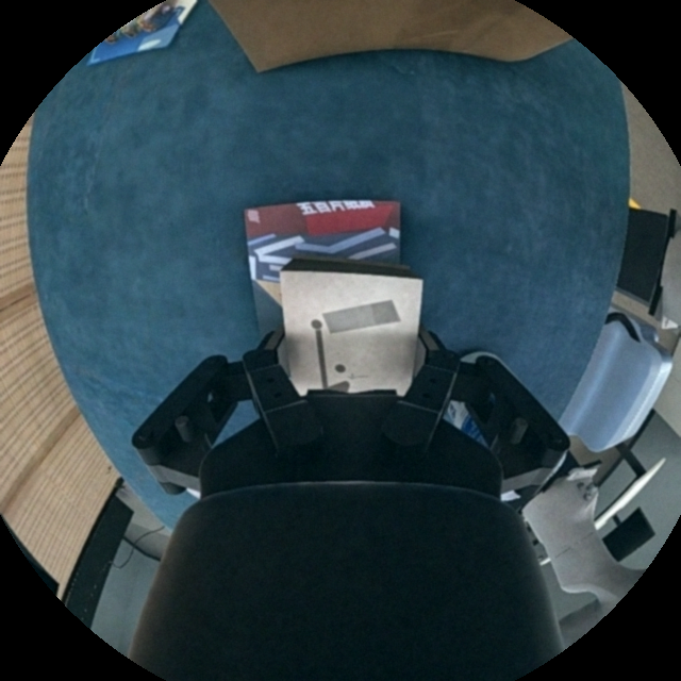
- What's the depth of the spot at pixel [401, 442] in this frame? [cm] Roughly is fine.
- 6 cm
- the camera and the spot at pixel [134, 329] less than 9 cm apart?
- No
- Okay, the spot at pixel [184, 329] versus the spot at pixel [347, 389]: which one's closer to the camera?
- The spot at pixel [347, 389]
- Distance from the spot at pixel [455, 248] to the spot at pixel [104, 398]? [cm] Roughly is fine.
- 41 cm
